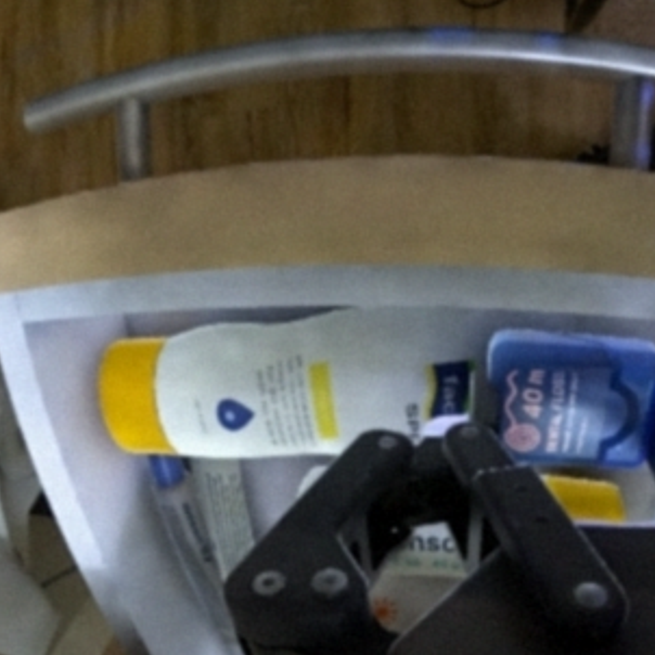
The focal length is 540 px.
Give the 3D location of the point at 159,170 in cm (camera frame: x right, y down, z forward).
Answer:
(-31.4, -29.2, 94.3)

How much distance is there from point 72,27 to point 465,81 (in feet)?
2.485

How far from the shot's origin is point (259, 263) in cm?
9.5

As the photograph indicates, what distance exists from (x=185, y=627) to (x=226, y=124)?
826 mm

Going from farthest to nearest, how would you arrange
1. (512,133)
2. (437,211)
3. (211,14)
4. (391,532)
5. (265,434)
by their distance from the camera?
(211,14) > (512,133) > (265,434) > (391,532) > (437,211)

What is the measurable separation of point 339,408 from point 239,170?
10.4 cm

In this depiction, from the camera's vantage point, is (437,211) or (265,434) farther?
(265,434)

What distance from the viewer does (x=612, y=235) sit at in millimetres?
78

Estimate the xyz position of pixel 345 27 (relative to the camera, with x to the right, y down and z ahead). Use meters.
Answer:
(0.003, -0.486, 0.789)

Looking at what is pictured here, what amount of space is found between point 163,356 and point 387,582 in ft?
0.392

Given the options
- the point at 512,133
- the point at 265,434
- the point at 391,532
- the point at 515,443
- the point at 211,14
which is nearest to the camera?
the point at 391,532

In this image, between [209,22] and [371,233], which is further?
[209,22]

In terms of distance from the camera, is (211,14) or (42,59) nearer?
(211,14)

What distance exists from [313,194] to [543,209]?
3.7 cm

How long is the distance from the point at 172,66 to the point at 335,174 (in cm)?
7.2

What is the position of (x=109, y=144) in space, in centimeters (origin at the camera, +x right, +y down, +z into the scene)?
(-42.4, -35.7, 95.0)

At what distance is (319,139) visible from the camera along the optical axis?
33.77 inches

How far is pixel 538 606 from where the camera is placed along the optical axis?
65mm

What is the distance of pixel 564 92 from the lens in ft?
2.403

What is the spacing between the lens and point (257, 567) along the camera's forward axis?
0.082 metres

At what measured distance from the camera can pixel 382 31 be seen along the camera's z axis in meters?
0.113

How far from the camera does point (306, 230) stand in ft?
0.298

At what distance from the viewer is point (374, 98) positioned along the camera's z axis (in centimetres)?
81.5
